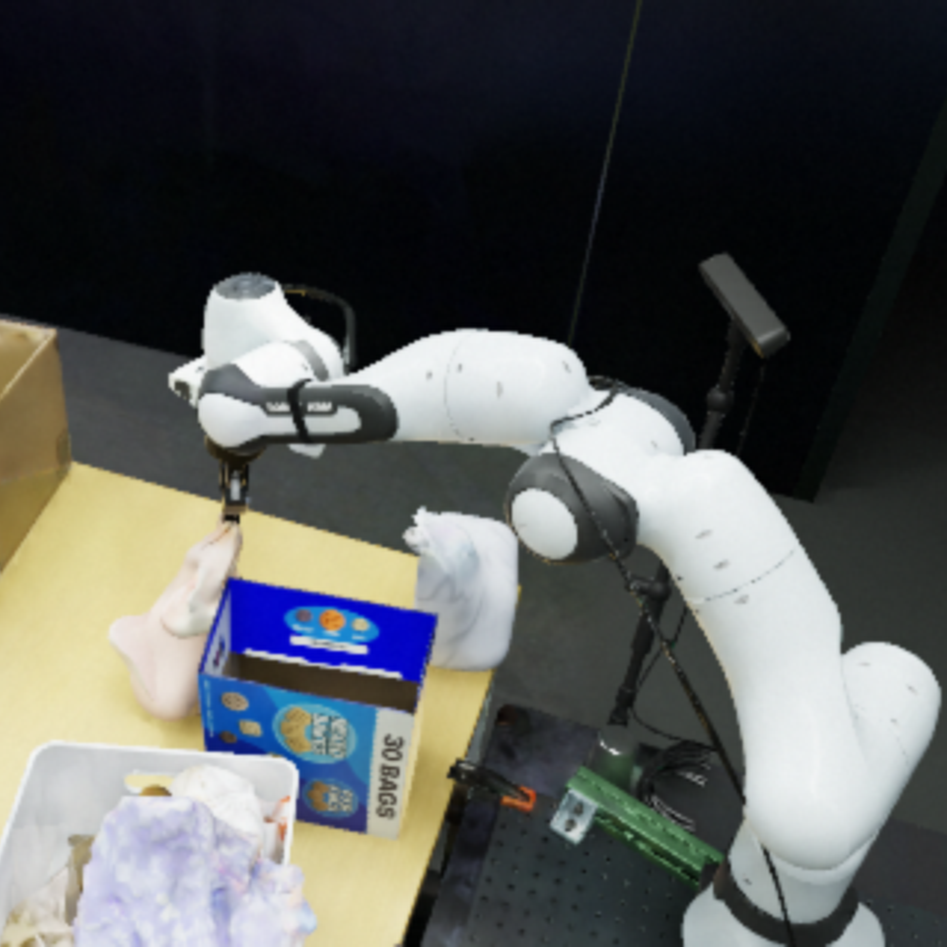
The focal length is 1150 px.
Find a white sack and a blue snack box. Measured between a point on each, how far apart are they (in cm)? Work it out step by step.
White sack: at (454, 566), depth: about 148.8 cm
Blue snack box: at (356, 723), depth: about 126.7 cm
Offset across the image: about 19.5 cm
Depth offset = 148.8 - 126.7 = 22.1 cm
Distance = sqrt(offset across the image^2 + depth offset^2) = sqrt(19.5^2 + 22.1^2) = 29.5 cm
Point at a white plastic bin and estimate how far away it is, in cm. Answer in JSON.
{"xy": [93, 776], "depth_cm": 128.4}
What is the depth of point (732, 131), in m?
2.66
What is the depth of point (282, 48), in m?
2.83
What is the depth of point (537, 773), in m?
1.48
